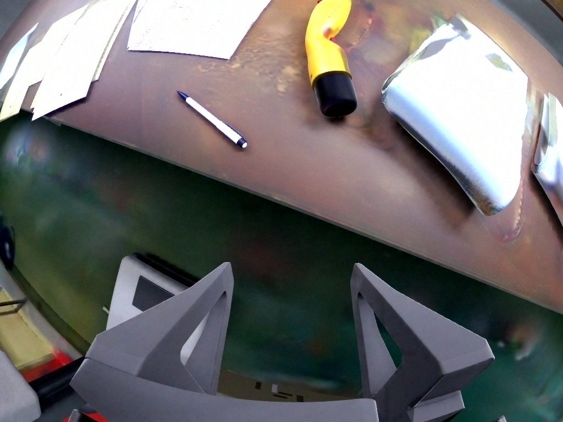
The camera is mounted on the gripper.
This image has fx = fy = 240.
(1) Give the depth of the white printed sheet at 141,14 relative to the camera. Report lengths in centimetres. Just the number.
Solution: 31.0
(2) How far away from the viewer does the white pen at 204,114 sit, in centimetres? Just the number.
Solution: 26.6
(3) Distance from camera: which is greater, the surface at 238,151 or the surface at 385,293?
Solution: surface at 238,151
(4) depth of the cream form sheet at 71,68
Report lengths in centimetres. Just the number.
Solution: 29.6
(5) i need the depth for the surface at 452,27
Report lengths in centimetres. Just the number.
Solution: 28.4
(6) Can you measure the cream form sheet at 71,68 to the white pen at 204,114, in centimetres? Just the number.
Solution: 37.2
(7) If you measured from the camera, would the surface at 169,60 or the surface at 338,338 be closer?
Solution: surface at 169,60
